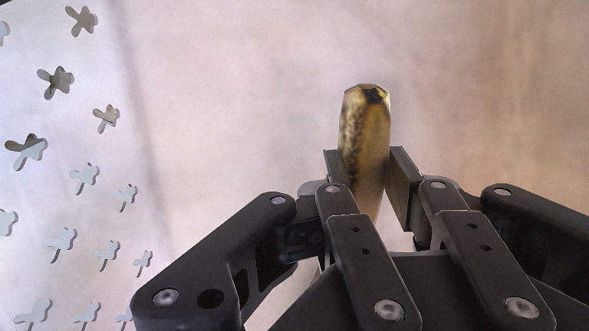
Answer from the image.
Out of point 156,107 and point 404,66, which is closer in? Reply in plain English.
Of point 156,107 and point 404,66, the camera is closer to point 404,66.
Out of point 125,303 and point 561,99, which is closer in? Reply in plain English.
Of point 125,303 and point 561,99, the camera is closer to point 561,99.
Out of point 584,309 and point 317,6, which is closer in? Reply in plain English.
Of point 584,309 and point 317,6, the camera is closer to point 584,309.
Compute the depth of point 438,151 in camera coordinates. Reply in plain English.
From where the picture was taken, point 438,151 is about 196 millimeters away.
